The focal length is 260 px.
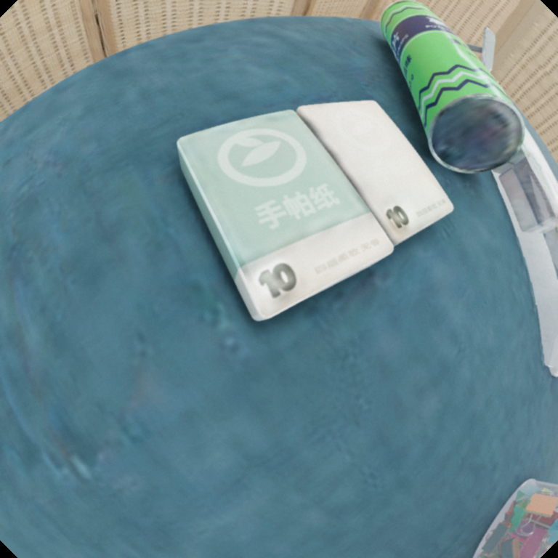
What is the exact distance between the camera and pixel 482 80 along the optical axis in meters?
0.084

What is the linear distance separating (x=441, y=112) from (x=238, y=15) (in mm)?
652

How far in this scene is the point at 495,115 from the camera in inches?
3.52

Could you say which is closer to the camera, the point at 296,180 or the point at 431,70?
the point at 296,180

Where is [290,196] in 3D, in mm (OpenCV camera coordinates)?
(4, -27, 84)

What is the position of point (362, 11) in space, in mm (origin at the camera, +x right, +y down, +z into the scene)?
(325, -1047, 609)

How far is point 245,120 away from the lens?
0.089 m

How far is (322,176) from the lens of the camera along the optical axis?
8.9 cm

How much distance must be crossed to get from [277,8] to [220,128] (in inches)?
26.83

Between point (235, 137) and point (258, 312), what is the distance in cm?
6.3

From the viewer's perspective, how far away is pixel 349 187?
91mm

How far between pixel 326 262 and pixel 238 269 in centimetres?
2.7

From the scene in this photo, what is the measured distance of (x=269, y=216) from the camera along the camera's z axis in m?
0.081

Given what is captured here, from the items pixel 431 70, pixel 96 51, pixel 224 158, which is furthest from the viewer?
pixel 96 51

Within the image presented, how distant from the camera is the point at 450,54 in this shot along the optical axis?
97 mm

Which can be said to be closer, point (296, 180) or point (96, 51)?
point (296, 180)

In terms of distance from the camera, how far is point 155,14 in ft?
1.089

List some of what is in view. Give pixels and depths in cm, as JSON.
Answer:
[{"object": "green chips can", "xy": [476, 137], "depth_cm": 11.0}]
